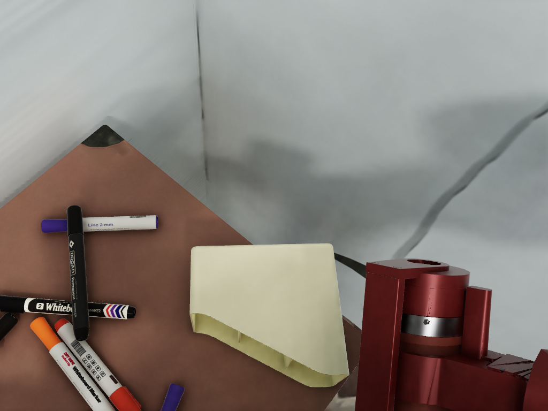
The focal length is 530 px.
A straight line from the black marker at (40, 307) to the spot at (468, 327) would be 43.1 centimetres long.
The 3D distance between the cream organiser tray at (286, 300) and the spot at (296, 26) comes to 36.5 centimetres.
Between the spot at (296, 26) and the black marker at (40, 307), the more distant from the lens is the spot at (296, 26).
